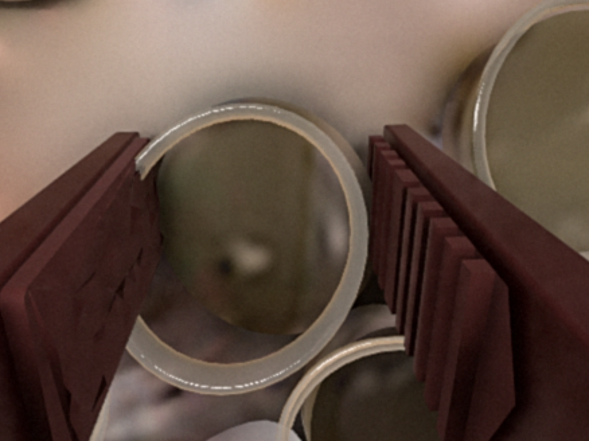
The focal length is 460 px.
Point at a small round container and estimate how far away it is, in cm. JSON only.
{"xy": [258, 230], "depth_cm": 7.8}
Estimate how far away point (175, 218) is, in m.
0.08
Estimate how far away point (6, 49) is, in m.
0.08
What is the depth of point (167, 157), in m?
0.08
